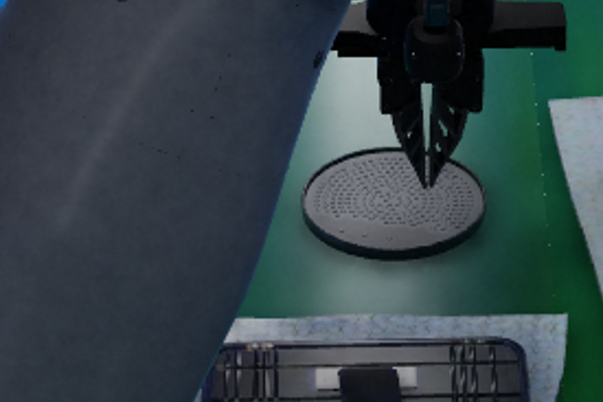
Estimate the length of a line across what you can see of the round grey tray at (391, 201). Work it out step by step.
Actual size ≈ 10.1 cm
Edges: (300, 204), (486, 204)
Size in pixels = 486 − 300 = 186 px
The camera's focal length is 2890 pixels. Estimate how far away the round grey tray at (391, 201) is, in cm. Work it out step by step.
Distance = focal length × actual size / size in pixels = 2890 × 10.1 / 186 = 156.9 cm
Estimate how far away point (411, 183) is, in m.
1.592
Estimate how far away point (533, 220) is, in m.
1.573
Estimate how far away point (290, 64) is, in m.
0.775
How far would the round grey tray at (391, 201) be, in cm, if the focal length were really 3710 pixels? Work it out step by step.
Distance = focal length × actual size / size in pixels = 3710 × 10.1 / 186 = 201.5 cm
